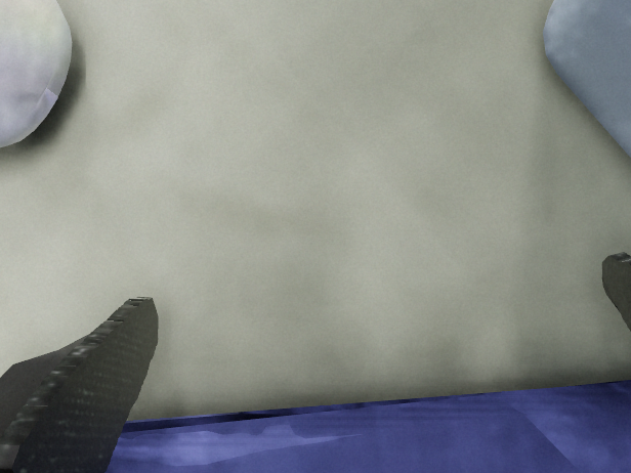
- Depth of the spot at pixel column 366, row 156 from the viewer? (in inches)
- 5.9 in
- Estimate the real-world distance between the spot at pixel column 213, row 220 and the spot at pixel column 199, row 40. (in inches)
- 2.0 in
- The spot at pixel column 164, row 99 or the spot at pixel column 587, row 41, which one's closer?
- The spot at pixel column 587, row 41
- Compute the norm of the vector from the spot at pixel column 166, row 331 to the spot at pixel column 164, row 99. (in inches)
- 2.5 in
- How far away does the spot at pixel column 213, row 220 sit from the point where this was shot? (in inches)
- 5.9 in
